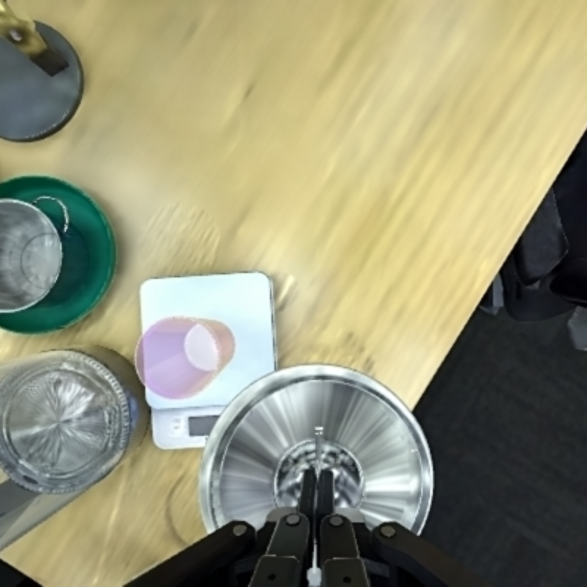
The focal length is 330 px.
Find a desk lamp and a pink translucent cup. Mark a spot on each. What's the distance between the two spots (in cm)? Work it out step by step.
Desk lamp: pixel (38, 94), depth ≈ 40.3 cm
Pink translucent cup: pixel (162, 357), depth ≈ 33.5 cm
Difference across the image ≈ 35.4 cm
Depth difference = 40.3 - 33.5 = 6.8 cm
Distance = √(difference across the image² + depth difference²) = √(35.4² + 6.8²) = 36.0 cm
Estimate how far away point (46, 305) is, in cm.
37.8
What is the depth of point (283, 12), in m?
0.413
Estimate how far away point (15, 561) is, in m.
0.403
